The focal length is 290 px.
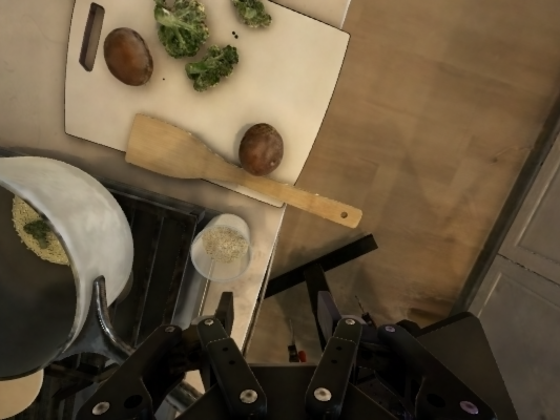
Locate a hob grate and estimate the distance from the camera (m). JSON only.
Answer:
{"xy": [163, 210], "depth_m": 0.333}

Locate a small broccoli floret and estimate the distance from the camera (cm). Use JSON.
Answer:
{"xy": [250, 14], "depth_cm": 30.5}

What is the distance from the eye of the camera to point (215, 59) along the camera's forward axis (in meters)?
0.311

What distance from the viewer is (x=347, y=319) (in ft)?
0.508

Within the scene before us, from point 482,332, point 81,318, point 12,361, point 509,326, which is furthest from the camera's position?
point 509,326

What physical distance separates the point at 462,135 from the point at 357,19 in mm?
654

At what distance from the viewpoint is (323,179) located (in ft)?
4.323

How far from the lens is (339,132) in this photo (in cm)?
127.2

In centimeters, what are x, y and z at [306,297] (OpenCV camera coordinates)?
(12.6, 43.4, 145.4)

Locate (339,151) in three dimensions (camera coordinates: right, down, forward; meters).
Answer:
(0.258, -0.256, 1.291)

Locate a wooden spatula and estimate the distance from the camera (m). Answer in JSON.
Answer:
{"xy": [179, 153], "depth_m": 0.347}

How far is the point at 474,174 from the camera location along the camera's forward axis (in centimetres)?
132.2

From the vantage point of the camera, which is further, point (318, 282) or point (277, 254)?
point (277, 254)

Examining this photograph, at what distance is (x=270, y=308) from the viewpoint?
1466 mm

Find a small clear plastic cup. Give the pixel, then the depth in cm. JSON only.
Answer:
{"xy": [222, 271], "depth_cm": 35.1}

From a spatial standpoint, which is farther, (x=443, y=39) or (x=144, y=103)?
(x=443, y=39)

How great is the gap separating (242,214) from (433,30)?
126.0 cm

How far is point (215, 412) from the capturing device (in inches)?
3.94

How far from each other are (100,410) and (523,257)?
145.6cm

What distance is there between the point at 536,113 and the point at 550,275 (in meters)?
0.677

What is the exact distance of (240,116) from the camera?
345mm

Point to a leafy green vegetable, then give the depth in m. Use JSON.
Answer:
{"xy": [188, 17], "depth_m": 0.304}
